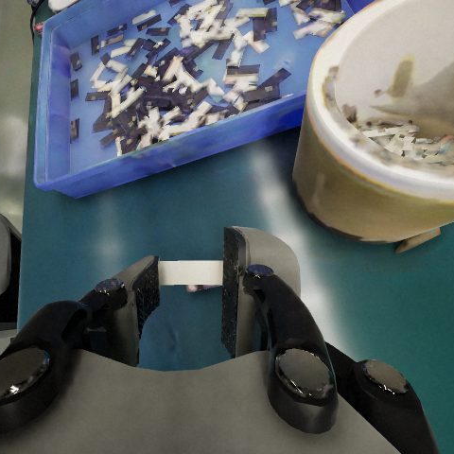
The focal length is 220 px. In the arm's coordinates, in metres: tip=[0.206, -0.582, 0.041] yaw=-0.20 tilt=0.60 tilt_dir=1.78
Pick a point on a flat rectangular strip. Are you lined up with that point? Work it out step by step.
Flat rectangular strip: pixel (321, 15)
Going straight down, the gripper lands at: (215, 272)
Error right in the picture ~ 0.108 m
Error up in the picture ~ 0.239 m
Picture right, in the arm's axes = (cos(yaw), sin(yaw)) = (cos(-0.20), sin(-0.20)) = (0.980, -0.199)
Picture up, in the arm's axes = (-sin(yaw), cos(yaw)) = (0.199, 0.980)
Move = error right * picture right + error up * picture up = 0.108 * (0.980, -0.199) + 0.239 * (0.199, 0.980) = (0.153, 0.213) m
New position = tip + move = (0.206, -0.582) + (0.153, 0.213) = (0.359, -0.369) m
Length of the move = sqrt(0.153**2 + 0.213**2) = 0.262 m
Lined up (within 0.02 m)? 0.262 >= 0.02, so no
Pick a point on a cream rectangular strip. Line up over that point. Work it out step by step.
Cream rectangular strip: pixel (192, 85)
Going straight down, the gripper lands at: (215, 272)
Error right in the picture ~ -0.022 m
Error up in the picture ~ 0.194 m
Picture right, in the arm's axes = (cos(yaw), sin(yaw)) = (cos(-0.20), sin(-0.20)) = (0.980, -0.199)
Picture up, in the arm's axes = (-sin(yaw), cos(yaw)) = (0.199, 0.980)
Move = error right * picture right + error up * picture up = -0.022 * (0.980, -0.199) + 0.194 * (0.199, 0.980) = (0.017, 0.194) m
New position = tip + move = (0.206, -0.582) + (0.017, 0.194) = (0.223, -0.388) m
Length of the move = sqrt(0.017**2 + 0.194**2) = 0.195 m
Already lined up (within 0.02 m)? 0.195 >= 0.02, so no
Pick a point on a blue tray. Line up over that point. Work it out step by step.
Blue tray: pixel (86, 18)
Going straight down, the gripper lands at: (215, 272)
Error right in the picture ~ -0.162 m
Error up in the picture ~ 0.325 m
Picture right, in the arm's axes = (cos(yaw), sin(yaw)) = (cos(-0.20), sin(-0.20)) = (0.980, -0.199)
Picture up, in the arm's axes = (-sin(yaw), cos(yaw)) = (0.199, 0.980)
Move = error right * picture right + error up * picture up = -0.162 * (0.980, -0.199) + 0.325 * (0.199, 0.980) = (-0.094, 0.351) m
New position = tip + move = (0.206, -0.582) + (-0.094, 0.351) = (0.112, -0.231) m
Length of the move = sqrt((-0.094)**2 + 0.351**2) = 0.363 m
Already lined up (within 0.02 m)? 0.363 >= 0.02, so no
